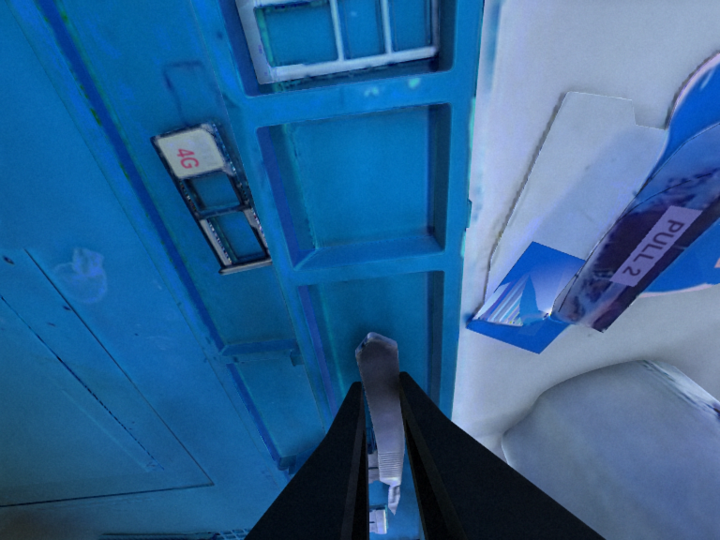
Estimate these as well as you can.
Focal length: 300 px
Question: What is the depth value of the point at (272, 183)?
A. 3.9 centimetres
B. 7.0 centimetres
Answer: B

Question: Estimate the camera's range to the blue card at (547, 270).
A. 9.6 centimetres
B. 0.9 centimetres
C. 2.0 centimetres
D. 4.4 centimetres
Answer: A

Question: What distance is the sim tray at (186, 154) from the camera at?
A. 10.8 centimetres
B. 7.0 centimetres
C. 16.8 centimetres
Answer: B

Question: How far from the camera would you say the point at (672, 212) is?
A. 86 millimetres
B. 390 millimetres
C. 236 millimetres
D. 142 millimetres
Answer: A

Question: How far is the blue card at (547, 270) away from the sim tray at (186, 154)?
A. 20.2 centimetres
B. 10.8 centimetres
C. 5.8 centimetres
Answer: B

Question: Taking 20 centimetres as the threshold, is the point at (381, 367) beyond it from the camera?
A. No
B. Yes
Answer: A

